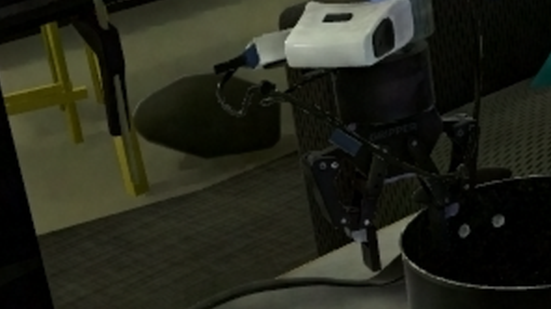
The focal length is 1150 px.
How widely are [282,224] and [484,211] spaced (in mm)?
1481

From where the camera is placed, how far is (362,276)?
1.164 meters

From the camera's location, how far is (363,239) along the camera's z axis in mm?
893

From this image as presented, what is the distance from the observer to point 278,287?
1.117 m

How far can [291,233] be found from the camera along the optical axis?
245.4 centimetres

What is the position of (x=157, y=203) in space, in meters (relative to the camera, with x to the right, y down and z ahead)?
(-0.276, 0.116, 2.768)

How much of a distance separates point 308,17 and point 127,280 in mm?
1627

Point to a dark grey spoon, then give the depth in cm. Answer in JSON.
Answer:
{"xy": [391, 268], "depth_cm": 115.6}

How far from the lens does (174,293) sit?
2277 millimetres

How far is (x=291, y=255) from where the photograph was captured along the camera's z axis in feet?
7.692

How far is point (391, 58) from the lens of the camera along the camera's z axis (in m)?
0.836

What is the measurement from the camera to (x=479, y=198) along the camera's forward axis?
104.0 cm

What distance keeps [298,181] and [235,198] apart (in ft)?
0.510

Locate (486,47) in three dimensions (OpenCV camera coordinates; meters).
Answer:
(0.322, -0.164, 1.739)
